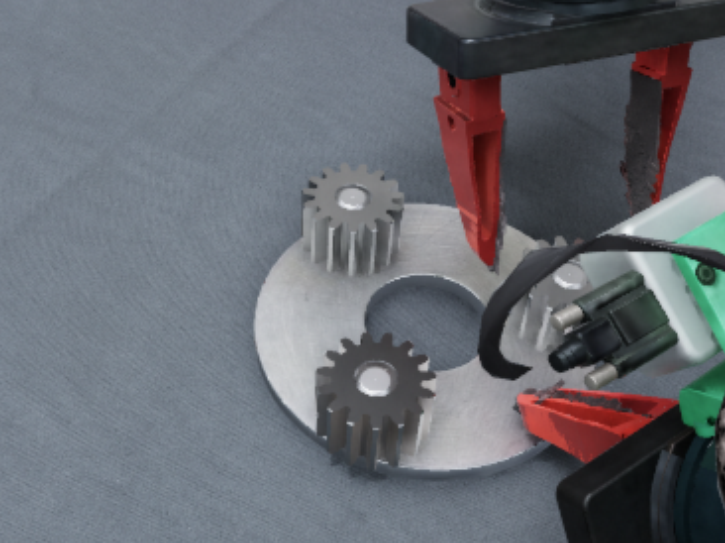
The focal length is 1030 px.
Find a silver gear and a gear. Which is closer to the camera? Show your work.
Silver gear: pixel (329, 232), depth ≈ 41.0 cm
Gear: pixel (397, 413), depth ≈ 34.8 cm
Comparison: 34.8 < 41.0
Closer: gear
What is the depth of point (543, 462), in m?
0.378
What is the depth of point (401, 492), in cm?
36.5
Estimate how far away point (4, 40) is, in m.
0.534
